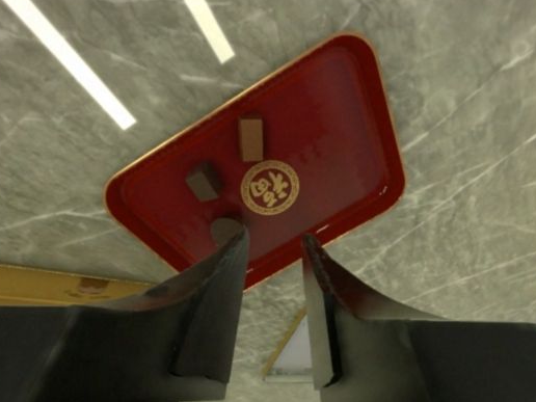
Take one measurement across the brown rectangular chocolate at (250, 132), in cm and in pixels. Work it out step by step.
Physical span ≈ 3.6 cm
Edges: (249, 114), (252, 160)
Span in pixels = √((252 - 249)² + (160 - 114)²) = 46 px
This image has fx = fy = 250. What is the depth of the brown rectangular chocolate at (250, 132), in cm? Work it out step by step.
Distance from the camera = focal length · physical span / span in pixels = 250 · 3.6 / 46 = 19.6 cm
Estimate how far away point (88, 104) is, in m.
0.18
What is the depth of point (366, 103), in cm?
22.1
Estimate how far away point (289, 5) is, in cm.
17.7
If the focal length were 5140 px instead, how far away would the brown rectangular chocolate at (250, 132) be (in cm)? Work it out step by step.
Distance from the camera = focal length · physical span / span in pixels = 5140 · 3.6 / 46 = 402.3 cm
